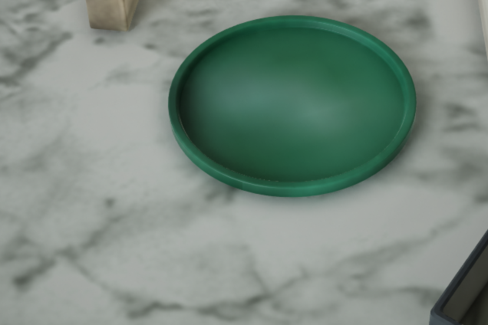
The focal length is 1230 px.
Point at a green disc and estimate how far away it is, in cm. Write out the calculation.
Pixel: (340, 78)
Endpoints: (168, 106), (416, 106)
Size in pixels = 416 - 168 = 248 px
True size ≈ 8.7 cm
Depth = focal length × true size / size in pixels = 1230 × 8.7 / 248 = 43.1 cm
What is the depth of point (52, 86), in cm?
44.8
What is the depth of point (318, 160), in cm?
41.7
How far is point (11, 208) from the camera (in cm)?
40.7
